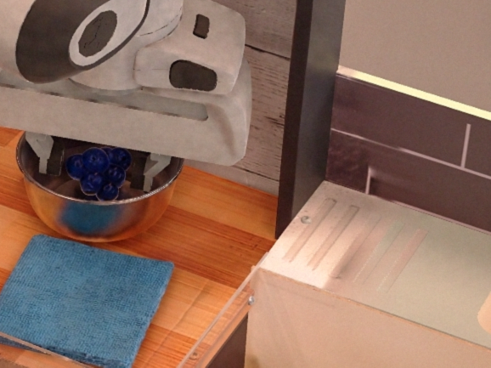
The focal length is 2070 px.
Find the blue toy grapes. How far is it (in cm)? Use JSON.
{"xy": [93, 176], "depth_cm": 144.8}
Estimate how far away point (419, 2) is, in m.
2.007
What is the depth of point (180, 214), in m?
1.455
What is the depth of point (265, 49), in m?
1.413
